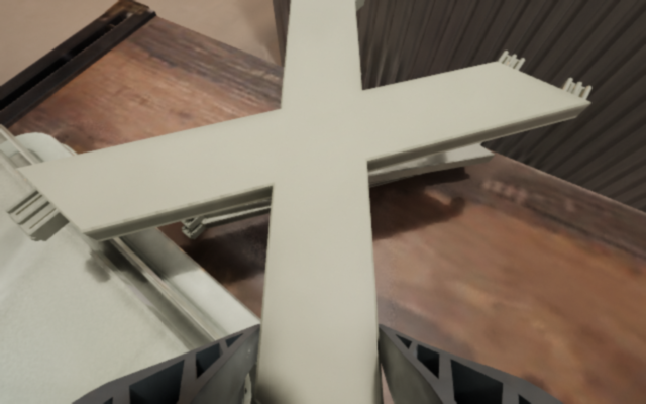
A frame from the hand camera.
Q: What's the camera depth reading for the point at (85,357)? I need it in centimetres. Tell me briefly.
A: The distance between the lens and the point at (85,357) is 12.3 cm.
Q: What's the camera depth reading for the point at (16,272)? I need it in centimetres. Tell me briefly.
A: The distance between the lens and the point at (16,272) is 13.9 cm.
Q: What's the camera depth reading for the point at (408,129)? I need it in centimetres. Tell me briefly.
A: The distance between the lens and the point at (408,129) is 10.8 cm.
Q: What's the camera depth reading for the point at (93,293)? I need it in centimetres. Tell me briefly.
A: The distance between the lens and the point at (93,293) is 13.5 cm.
Q: What's the camera depth reading for the point at (331,343)? I need it in centimetres. Tell me briefly.
A: The distance between the lens and the point at (331,343) is 7.7 cm.
Q: What's the camera depth reading for the point at (144,296)? I need it in centimetres. Tell me briefly.
A: The distance between the lens and the point at (144,296) is 13.7 cm.
